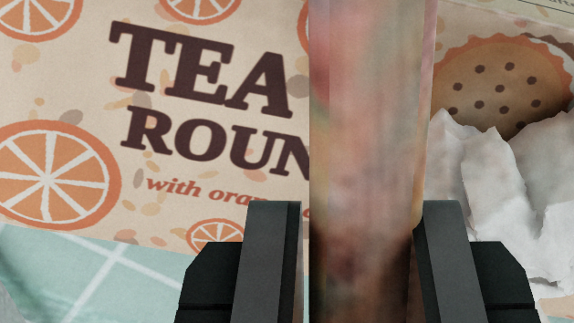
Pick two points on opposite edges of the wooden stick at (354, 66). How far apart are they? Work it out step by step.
True size ≈ 1.4 cm
Endpoints: (308, 66), (433, 66)
Apparent size = 433 - 308 = 125 px
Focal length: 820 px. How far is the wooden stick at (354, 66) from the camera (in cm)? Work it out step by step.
Depth = focal length * true size / apparent size = 820 * 1.4 / 125 = 9.2 cm
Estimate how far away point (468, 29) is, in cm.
17.4
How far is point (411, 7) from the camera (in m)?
0.082
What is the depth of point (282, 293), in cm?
9.1
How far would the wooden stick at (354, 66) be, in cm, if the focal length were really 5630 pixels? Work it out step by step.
Depth = focal length * true size / apparent size = 5630 * 1.4 / 125 = 63.1 cm
